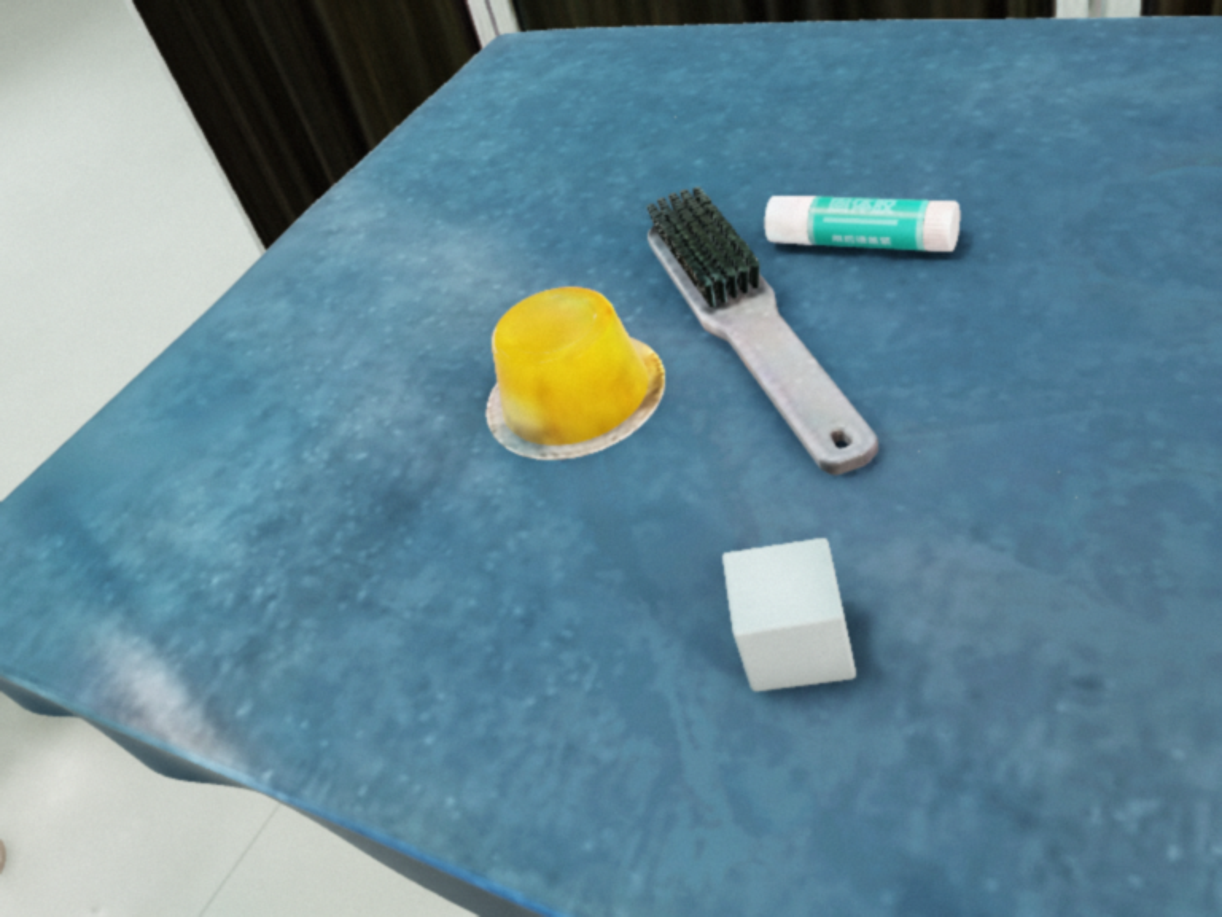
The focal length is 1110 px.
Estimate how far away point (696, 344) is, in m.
0.541
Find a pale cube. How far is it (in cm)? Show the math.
Position in the image: (766, 586)
Opposite edges: (776, 544), (800, 685)
Apparent span = √((800 - 776)² + (685 - 544)²) = 143 px
Actual span ≈ 5.0 cm
Distance = focal length · actual span / apparent span = 1110 · 5.0 / 143 = 38.8 cm
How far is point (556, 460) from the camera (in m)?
0.506
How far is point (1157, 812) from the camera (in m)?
0.334
